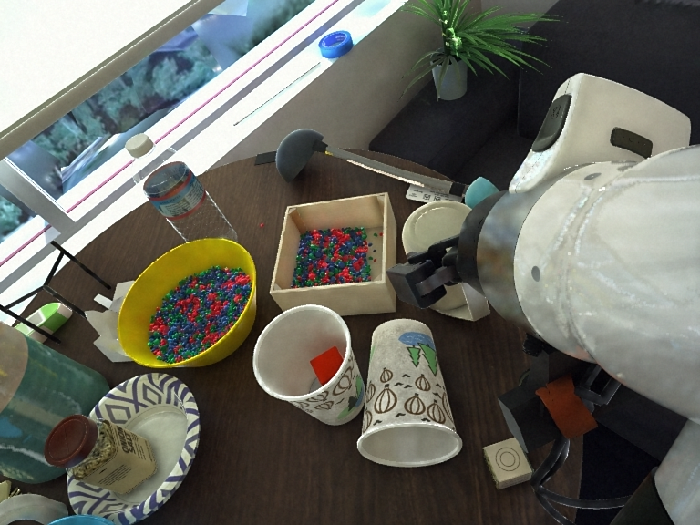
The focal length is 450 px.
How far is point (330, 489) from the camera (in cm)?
42.6
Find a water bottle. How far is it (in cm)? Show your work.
Pixel: (190, 205)
Edge pixels: (163, 215), (202, 185)
Apparent size = √((202 − 163)² + (215 − 185)²) = 49 px
Actual size ≈ 6.1 cm
Depth = focal length × actual size / apparent size = 450 × 6.1 / 49 = 56.0 cm
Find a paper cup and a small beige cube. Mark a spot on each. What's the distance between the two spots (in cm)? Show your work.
Paper cup: pixel (403, 415), depth ≈ 36.5 cm
Small beige cube: pixel (503, 459), depth ≈ 37.6 cm
Difference across the image ≈ 9.4 cm
Depth difference = 37.6 − 36.5 = 1.1 cm
Straight-line distance = √(difference across the image² + depth difference²) = √(9.4² + 1.1²) = 9.5 cm
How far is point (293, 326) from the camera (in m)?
0.43
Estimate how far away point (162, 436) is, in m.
0.50
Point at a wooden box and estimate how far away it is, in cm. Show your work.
Pixel: (354, 211)
Edge pixels: (277, 254), (396, 254)
Apparent size = 396 − 277 = 119 px
Actual size ≈ 14.2 cm
Depth = focal length × actual size / apparent size = 450 × 14.2 / 119 = 53.7 cm
